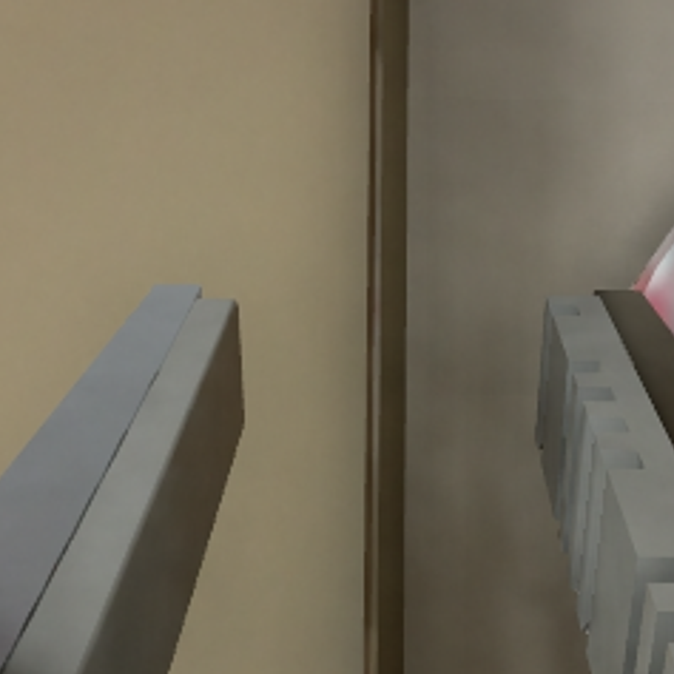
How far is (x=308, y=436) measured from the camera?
5.12 inches

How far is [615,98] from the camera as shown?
0.412ft

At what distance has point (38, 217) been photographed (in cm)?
13.6

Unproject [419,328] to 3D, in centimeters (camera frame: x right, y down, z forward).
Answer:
(1.0, -0.1, 12.2)

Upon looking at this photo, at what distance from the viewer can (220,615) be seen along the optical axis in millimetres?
127

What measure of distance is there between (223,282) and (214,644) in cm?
4.4

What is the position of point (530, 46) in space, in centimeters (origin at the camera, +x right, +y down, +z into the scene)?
(2.3, -3.5, 12.7)

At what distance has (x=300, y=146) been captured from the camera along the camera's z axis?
0.136 metres

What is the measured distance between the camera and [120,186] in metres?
0.136

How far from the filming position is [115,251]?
0.442 feet

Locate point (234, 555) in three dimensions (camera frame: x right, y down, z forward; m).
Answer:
(-0.012, 0.027, 0.128)

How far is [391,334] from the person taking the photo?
0.126 metres

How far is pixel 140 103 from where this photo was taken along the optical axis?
138 millimetres
